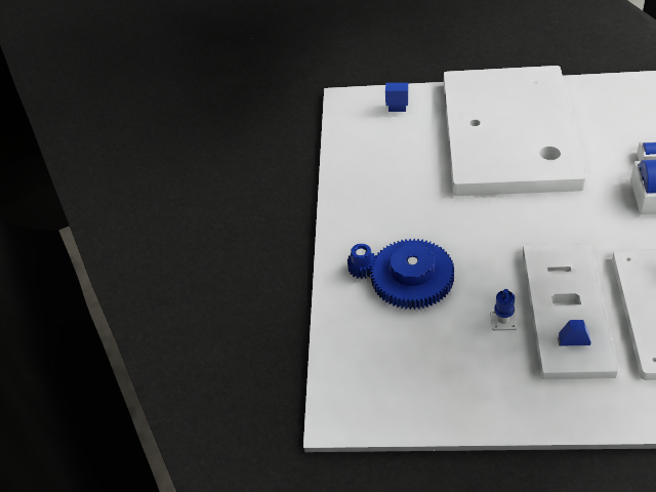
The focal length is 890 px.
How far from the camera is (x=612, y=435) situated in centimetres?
57.3

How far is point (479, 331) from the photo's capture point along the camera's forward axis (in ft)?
2.091

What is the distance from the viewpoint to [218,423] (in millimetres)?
612

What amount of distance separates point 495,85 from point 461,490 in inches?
15.33

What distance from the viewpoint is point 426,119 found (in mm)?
800

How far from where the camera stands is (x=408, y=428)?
0.589 metres

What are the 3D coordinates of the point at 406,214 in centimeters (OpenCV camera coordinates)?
(6.4, -2.5, 72.2)

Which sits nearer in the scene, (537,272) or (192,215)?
(537,272)

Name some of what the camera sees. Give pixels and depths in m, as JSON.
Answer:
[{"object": "blue toothed cylinder", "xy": [356, 267], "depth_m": 0.673}, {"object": "blue toothed disc", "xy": [386, 273], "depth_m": 0.667}, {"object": "blue stepped cylinder", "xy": [503, 300], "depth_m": 0.622}]

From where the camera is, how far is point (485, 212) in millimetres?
716

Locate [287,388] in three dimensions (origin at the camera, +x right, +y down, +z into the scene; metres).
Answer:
(-0.029, 0.101, 0.626)

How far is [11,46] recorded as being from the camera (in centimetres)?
95.4

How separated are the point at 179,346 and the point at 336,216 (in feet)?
0.552

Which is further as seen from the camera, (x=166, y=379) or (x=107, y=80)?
(x=107, y=80)

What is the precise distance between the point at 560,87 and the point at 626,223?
16.0 cm

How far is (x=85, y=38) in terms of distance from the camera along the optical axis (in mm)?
951

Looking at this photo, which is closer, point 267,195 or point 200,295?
point 200,295

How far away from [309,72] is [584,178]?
0.986 feet
